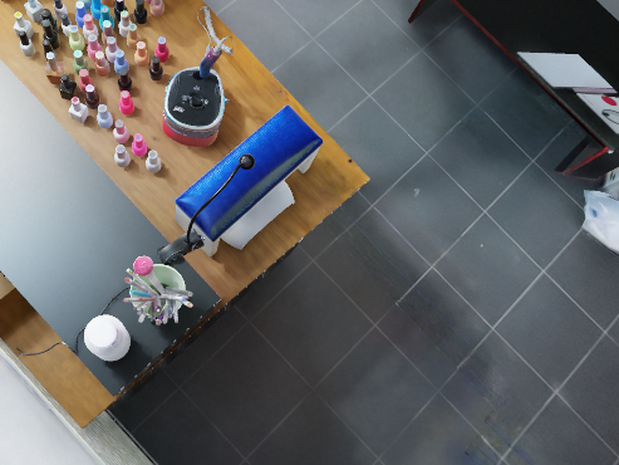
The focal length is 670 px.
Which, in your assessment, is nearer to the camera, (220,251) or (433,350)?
(220,251)

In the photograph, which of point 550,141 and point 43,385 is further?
point 550,141

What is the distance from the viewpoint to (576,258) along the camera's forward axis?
101.63 inches

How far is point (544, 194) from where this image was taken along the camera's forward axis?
2622 millimetres

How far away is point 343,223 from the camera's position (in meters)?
2.429

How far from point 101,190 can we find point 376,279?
1.314m

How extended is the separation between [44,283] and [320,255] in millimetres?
1277

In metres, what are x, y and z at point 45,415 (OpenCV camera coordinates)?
(-0.466, 0.323, 1.191)

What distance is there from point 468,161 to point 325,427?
3.699 ft

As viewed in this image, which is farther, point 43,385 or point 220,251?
point 220,251

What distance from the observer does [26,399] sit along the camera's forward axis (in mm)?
1159

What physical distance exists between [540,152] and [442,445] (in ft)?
3.888

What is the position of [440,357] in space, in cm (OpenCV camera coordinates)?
(45.5, 43.6, 237.8)

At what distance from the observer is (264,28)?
2.558m

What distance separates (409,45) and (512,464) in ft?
5.224

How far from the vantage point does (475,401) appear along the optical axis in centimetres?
236.5

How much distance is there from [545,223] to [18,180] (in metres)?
1.974

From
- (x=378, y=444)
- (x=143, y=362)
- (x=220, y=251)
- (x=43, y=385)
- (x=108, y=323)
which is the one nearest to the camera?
(x=108, y=323)

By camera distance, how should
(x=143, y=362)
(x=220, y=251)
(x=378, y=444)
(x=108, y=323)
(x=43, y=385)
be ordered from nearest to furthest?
(x=108, y=323) → (x=143, y=362) → (x=43, y=385) → (x=220, y=251) → (x=378, y=444)

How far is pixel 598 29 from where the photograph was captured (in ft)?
8.246

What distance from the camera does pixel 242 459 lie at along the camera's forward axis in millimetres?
2165

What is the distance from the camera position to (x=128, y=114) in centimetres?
150.2

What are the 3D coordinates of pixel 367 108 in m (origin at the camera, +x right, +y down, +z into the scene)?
(0.220, -0.471, 2.561)
